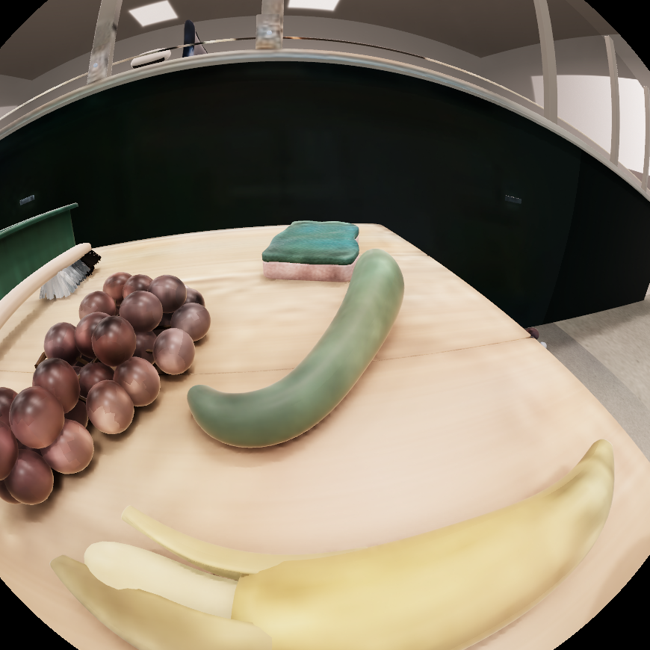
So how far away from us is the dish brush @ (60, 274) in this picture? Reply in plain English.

172 millimetres, roughly.

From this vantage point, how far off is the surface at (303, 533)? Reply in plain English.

Roughly 64 millimetres.

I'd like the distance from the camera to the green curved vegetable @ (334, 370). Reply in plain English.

It's about 96 millimetres away.

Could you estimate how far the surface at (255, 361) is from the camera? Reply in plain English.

About 127 millimetres.

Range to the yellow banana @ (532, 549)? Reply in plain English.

Looks like 32 millimetres.

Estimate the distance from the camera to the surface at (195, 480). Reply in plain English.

The surface at (195, 480) sits about 75 millimetres away.

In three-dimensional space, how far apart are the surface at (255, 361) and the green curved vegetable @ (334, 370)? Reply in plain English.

Approximately 47 millimetres.

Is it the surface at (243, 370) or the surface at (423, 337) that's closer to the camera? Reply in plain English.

the surface at (243, 370)

